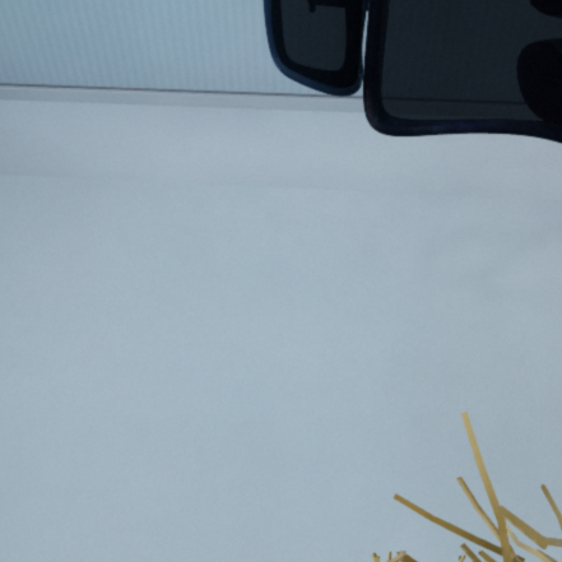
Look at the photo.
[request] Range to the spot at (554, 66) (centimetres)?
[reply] It's roughly 145.8 cm from the lens.
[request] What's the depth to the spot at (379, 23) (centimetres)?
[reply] It's 157.1 cm away.
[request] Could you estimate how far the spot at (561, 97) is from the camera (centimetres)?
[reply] Maybe 147.4 cm.
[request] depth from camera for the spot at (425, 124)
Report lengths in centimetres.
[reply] It's about 162.0 cm away.
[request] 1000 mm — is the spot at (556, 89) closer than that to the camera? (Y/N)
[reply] N.
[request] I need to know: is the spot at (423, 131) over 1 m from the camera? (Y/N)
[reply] Y.
